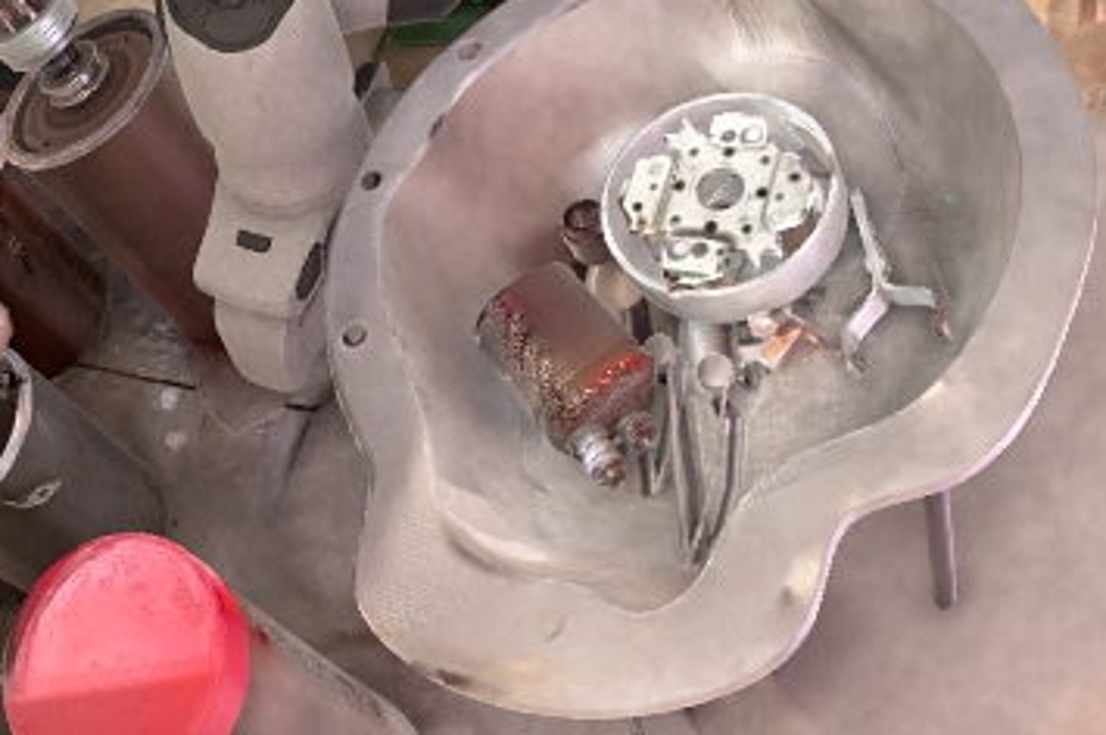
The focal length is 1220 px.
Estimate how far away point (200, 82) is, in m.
0.556
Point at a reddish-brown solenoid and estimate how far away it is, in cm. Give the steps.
Pixel: (584, 350)
Edge pixels: (498, 290), (648, 451)
Size in pixels = sqrt((648 - 498)^2 + (451 - 290)^2) = 220 px
Real size ≈ 10.5 cm
Depth = focal length * real size / size in pixels = 1220 * 10.5 / 220 = 58.2 cm
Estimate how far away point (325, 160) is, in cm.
62.4
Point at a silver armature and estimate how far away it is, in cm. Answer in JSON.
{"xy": [79, 66], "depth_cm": 69.2}
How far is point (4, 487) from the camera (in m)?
0.614
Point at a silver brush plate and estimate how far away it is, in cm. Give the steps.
Pixel: (780, 216)
Edge pixels: (640, 236), (800, 156)
Size in pixels = sqrt((800 - 640)^2 + (236 - 156)^2) = 179 px
Real size ≈ 8.8 cm
Depth = focal length * real size / size in pixels = 1220 * 8.8 / 179 = 60.0 cm
